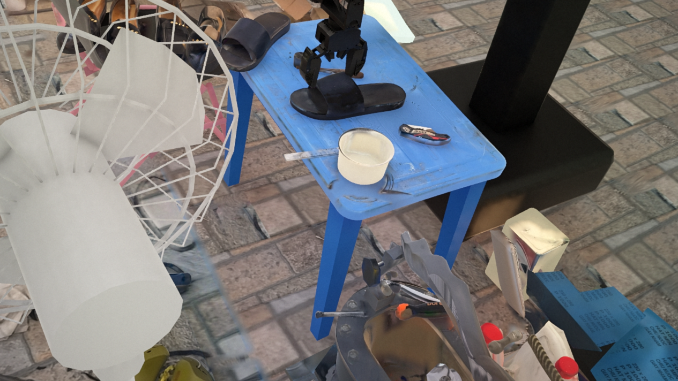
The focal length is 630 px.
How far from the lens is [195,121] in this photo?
0.716 meters

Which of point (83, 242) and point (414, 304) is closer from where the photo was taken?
point (83, 242)

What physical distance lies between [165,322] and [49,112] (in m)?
0.247

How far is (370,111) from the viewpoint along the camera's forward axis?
1.484m

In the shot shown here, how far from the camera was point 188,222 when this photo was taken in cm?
81.4

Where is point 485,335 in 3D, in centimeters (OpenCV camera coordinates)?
(33.4, 33.0, 144.0)

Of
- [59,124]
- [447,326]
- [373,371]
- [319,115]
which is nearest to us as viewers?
[59,124]

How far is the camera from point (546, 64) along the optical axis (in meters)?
1.787

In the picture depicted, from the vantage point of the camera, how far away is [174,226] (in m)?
0.710

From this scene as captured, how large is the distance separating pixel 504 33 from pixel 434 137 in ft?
1.708

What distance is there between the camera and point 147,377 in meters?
1.451

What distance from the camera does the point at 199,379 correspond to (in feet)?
4.844

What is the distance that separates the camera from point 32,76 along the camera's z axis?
64.3cm

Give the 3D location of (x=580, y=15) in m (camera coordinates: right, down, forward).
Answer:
(0.651, -0.471, 1.706)

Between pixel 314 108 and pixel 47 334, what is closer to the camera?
pixel 47 334

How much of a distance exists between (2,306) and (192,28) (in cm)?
120.4

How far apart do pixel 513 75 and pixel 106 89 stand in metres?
1.399
